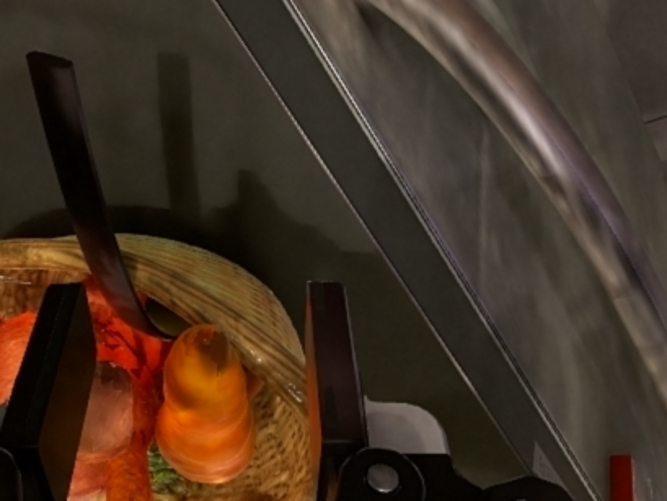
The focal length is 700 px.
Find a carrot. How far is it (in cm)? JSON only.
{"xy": [216, 418], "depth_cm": 20.8}
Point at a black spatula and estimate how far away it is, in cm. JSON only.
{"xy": [83, 193], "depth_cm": 18.6}
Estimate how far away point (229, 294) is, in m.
0.24
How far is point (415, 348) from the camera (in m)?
0.29
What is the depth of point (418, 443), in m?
0.10
